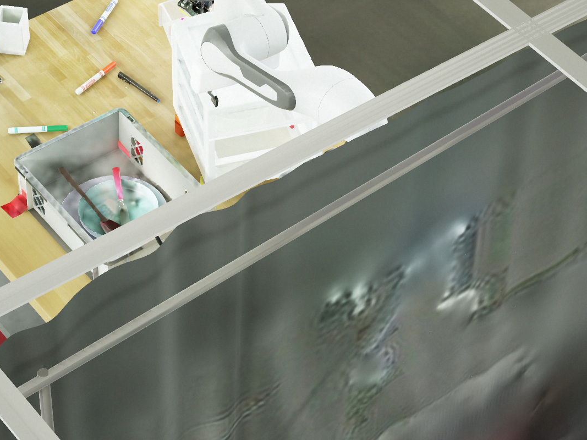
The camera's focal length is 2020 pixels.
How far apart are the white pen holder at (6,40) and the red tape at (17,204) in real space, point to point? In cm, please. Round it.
Around 52 centimeters, point to point.
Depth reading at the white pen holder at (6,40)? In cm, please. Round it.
The depth is 490 centimeters.
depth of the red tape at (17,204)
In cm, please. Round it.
Estimated at 457 centimeters.
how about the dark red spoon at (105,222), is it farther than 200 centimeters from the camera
yes
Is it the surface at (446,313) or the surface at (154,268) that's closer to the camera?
It looks like the surface at (154,268) is nearer.
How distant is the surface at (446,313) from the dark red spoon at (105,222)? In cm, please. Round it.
About 95 centimeters apart.
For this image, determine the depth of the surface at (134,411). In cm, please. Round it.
Around 339 centimeters.
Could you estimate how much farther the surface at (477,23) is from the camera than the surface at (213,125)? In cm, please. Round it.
Roughly 182 centimeters.
